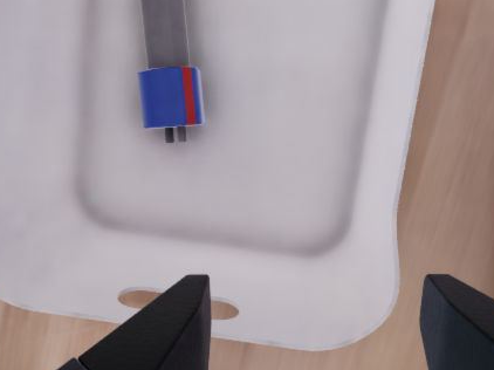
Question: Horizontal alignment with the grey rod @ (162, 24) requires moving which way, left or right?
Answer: left

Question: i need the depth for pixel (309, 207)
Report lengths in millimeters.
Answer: 269mm

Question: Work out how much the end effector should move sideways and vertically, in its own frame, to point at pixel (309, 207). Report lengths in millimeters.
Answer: right 10mm, down 46mm

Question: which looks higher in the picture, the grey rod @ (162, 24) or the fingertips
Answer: the grey rod @ (162, 24)

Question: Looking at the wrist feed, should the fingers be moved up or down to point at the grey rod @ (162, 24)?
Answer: up

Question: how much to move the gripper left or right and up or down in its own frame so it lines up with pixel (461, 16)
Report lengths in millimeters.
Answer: right 66mm, up 25mm

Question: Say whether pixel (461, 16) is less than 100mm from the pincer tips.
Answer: nope

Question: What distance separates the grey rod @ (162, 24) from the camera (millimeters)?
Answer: 238mm

